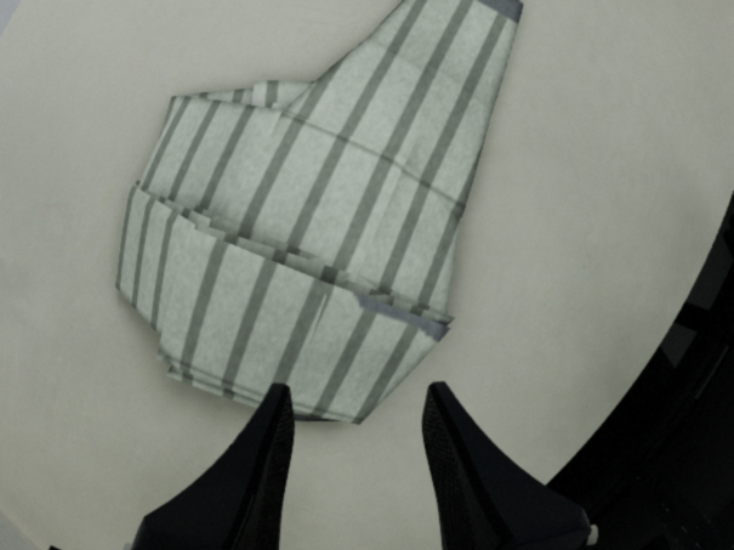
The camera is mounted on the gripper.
Is the shirt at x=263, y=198 right of the gripper or left of it?
left
How much up-down offset separates the surface at x=282, y=92 from the TCP's approach line in the tool frame, in millimetres? Just the number. Use signs: + is down.
-107
In the end effector frame, what up/down move lines me up with the shirt, in millimetres? Just the number. Count down as positive.
-51
